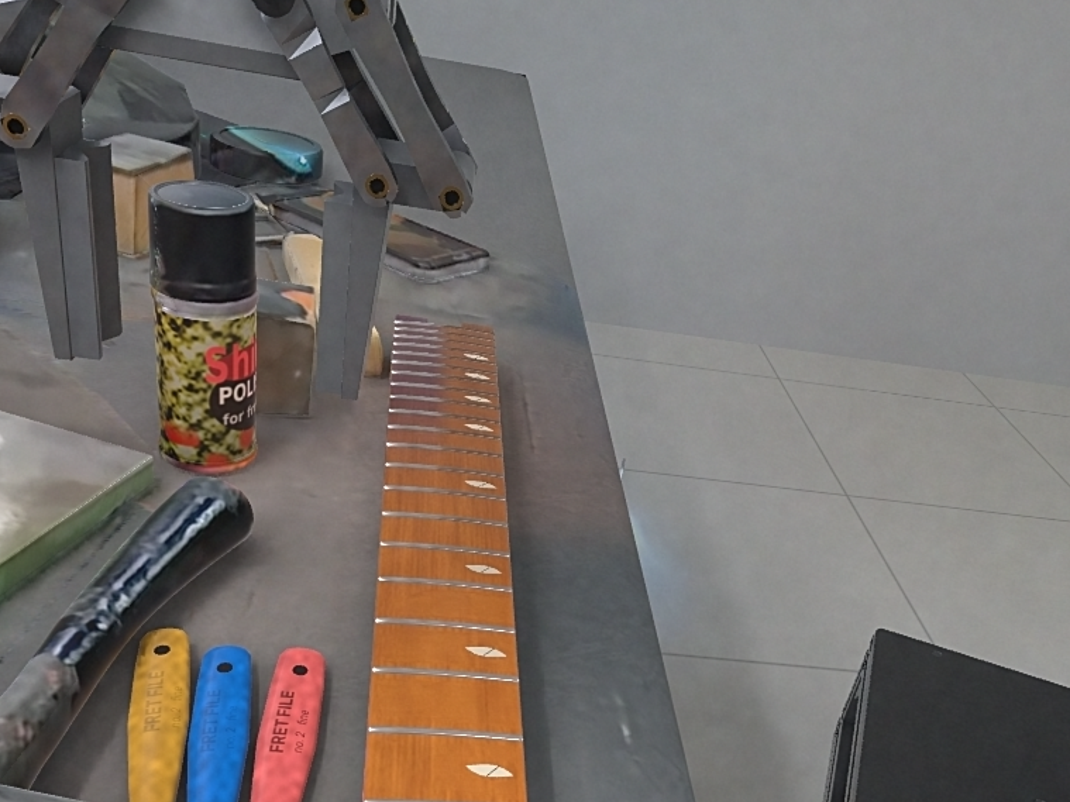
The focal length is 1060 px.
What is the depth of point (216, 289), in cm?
42.0
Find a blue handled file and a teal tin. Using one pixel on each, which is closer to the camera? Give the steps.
Blue handled file: at (222, 680), depth ≈ 34.5 cm
Teal tin: at (272, 157), depth ≈ 83.1 cm
Depths: 34.5 < 83.1
Closer: blue handled file
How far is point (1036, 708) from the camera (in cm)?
97.4
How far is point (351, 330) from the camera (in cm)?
29.9
